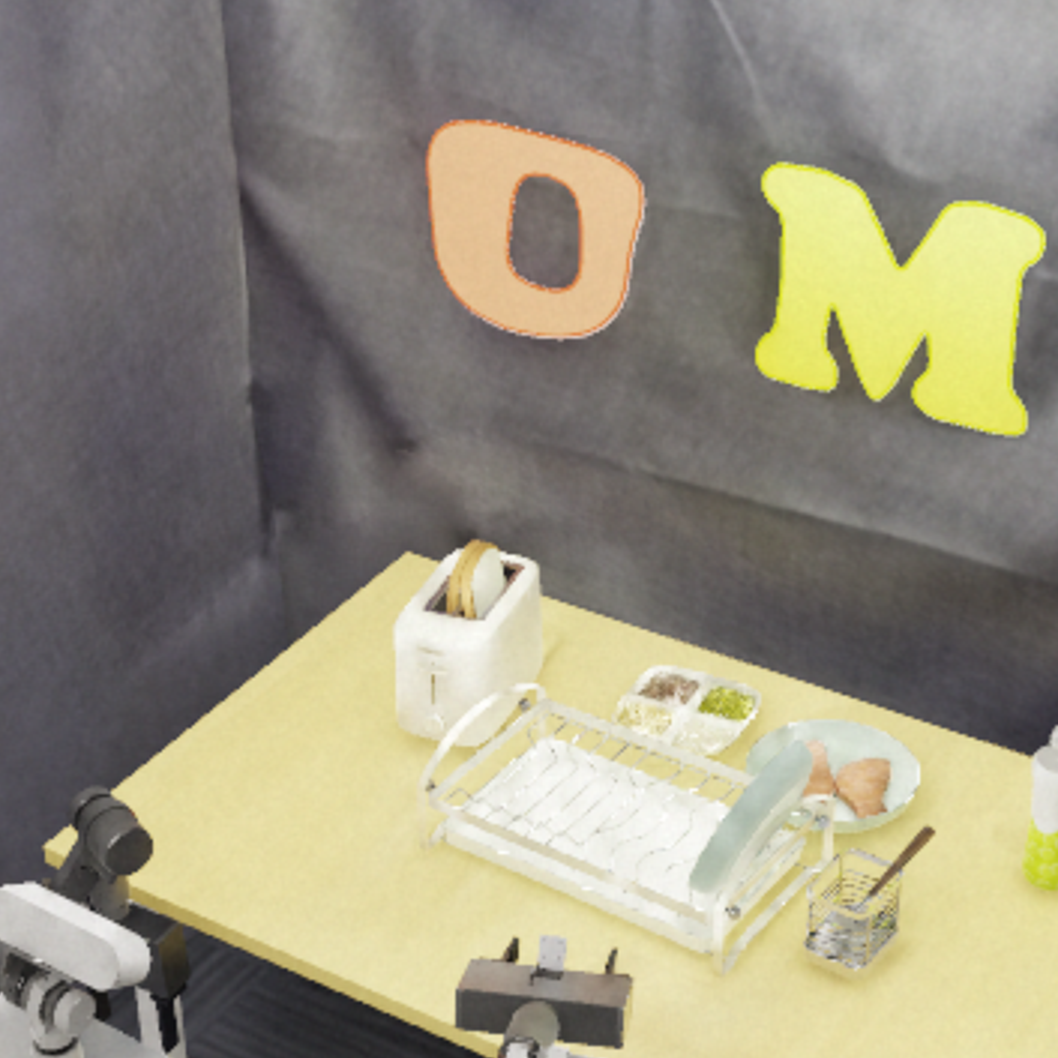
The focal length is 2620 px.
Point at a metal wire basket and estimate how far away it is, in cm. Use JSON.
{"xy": [873, 939], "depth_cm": 295.7}
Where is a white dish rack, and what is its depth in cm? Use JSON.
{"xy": [816, 813], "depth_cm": 303.9}
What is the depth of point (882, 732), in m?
3.24
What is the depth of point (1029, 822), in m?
3.13
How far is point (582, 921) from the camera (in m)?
3.03
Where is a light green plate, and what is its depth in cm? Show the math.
Location: (765, 801)
Opposite edges: (689, 889), (808, 750)
Size in the image = √((808 - 689)² + (889 - 750)²) = 183 px
True size ≈ 20.4 cm
Distance = focal length × true size / size in the image = 2620 × 20.4 / 183 = 292.1 cm
